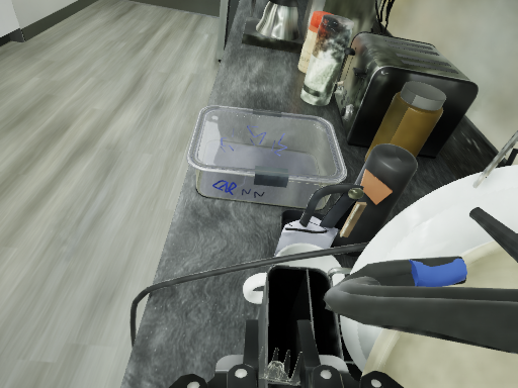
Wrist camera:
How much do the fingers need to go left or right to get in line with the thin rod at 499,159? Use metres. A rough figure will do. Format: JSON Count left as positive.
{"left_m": -0.13}
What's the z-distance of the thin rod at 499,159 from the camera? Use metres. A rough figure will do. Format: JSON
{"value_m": 0.19}
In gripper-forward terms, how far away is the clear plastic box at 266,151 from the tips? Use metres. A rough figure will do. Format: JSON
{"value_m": 0.40}
